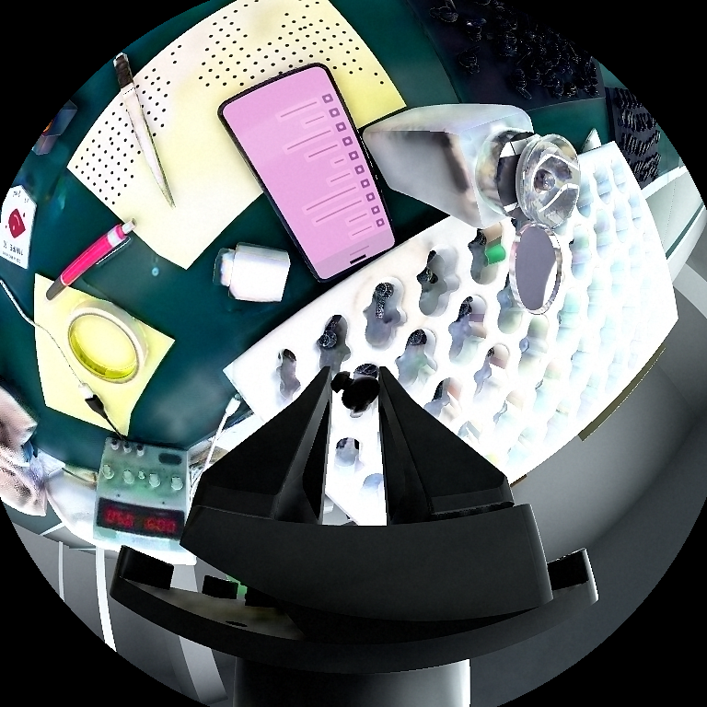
<question>Camera-wise, the point at x=388, y=67 or the bottle at x=457, y=164, which is closer?</question>
<answer>the bottle at x=457, y=164</answer>
<question>How far from the camera would you say the point at x=600, y=388 is?</question>
<answer>about 19.1 cm</answer>
<question>Checking: how far is the smartphone at x=280, y=117 from my camera right now?</question>
<answer>about 11.2 cm</answer>
